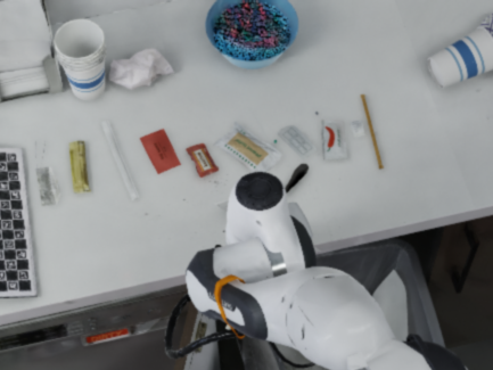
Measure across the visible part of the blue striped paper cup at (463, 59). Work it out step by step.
Real span: about 7.2 cm
Edge pixels: (456, 41), (470, 77)
Apparent span = sqrt((470 - 456)^2 + (77 - 41)^2) = 39 px
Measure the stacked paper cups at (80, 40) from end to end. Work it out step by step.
Real span: about 9.1 cm
Edge pixels: (53, 40), (104, 40)
Apparent span = 104 - 53 = 51 px
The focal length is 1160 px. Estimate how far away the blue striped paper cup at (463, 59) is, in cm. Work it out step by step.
Depth = focal length * real span / apparent span = 1160 * 7.2 / 39 = 214.2 cm
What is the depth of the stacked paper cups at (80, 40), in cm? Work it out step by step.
Depth = focal length * real span / apparent span = 1160 * 9.1 / 51 = 207.0 cm
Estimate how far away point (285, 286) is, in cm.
142.1
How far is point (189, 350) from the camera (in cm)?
158.2
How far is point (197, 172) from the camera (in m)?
2.088
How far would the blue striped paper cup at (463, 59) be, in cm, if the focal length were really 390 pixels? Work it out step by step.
Depth = focal length * real span / apparent span = 390 * 7.2 / 39 = 72.0 cm
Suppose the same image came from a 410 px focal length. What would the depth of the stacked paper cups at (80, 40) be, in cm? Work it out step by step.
Depth = focal length * real span / apparent span = 410 * 9.1 / 51 = 73.2 cm
